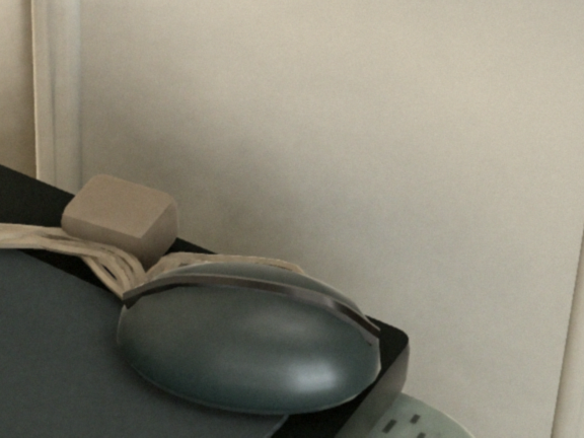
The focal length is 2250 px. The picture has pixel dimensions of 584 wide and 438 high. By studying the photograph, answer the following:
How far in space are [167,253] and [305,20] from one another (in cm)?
10.8

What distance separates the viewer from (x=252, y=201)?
3.124ft

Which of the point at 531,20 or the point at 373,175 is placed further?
the point at 373,175

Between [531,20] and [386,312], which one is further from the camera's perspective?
[386,312]

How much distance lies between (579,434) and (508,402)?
0.034m

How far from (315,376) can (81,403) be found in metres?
0.087

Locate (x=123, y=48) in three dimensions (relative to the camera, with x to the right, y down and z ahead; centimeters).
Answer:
(-7.1, -7.2, 94.7)

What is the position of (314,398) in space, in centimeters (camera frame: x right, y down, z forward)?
(0.8, 6.5, 81.5)

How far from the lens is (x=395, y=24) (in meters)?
0.861

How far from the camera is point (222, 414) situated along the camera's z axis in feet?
2.691

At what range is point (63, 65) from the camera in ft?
3.174

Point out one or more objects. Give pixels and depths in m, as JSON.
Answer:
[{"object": "computer mouse", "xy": [197, 309], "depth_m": 0.815}]

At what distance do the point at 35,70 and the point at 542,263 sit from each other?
24.6 cm

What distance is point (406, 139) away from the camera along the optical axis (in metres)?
0.888

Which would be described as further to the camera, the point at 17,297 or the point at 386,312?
the point at 386,312

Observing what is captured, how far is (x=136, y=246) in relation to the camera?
0.872m

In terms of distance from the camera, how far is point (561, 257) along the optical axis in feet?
2.875

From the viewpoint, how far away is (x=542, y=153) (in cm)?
85.5
